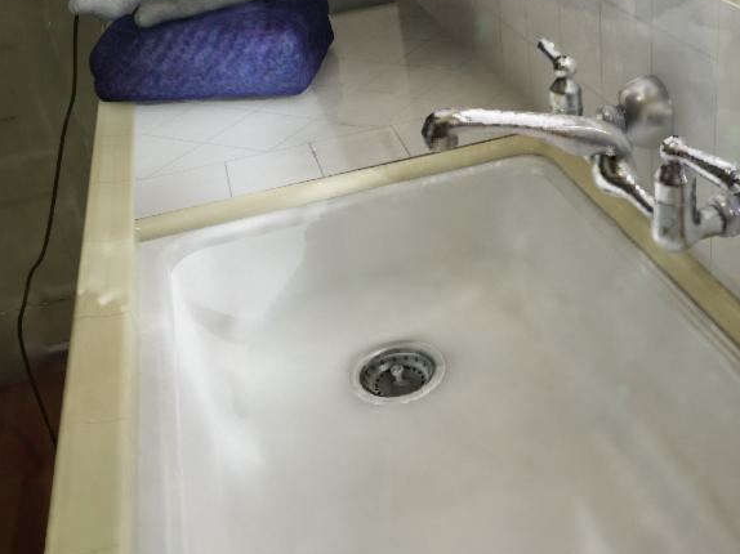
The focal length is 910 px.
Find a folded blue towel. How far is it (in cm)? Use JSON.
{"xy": [230, 65], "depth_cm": 129.7}
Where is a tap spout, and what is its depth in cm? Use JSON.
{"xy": [445, 134], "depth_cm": 68.8}
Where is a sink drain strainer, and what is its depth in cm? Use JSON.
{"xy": [402, 369], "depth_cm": 103.7}
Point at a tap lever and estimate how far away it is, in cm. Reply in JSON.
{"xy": [672, 146], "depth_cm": 62.3}
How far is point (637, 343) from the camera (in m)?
0.89
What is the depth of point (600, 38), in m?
0.94
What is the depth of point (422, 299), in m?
1.13
